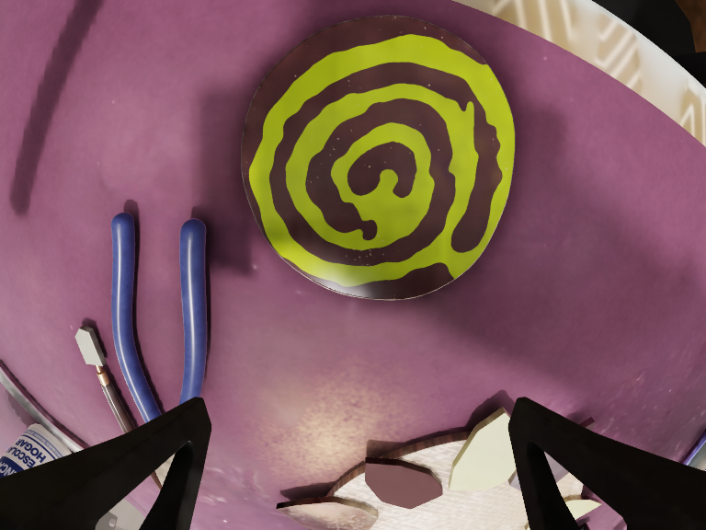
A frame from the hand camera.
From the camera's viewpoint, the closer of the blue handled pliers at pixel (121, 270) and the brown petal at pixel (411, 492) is the blue handled pliers.
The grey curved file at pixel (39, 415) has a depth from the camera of 19.5 cm.
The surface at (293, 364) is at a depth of 17.1 cm.
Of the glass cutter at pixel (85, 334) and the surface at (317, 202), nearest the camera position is the surface at (317, 202).
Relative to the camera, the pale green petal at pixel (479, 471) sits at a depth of 17.8 cm.
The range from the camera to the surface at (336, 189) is 13.5 cm.
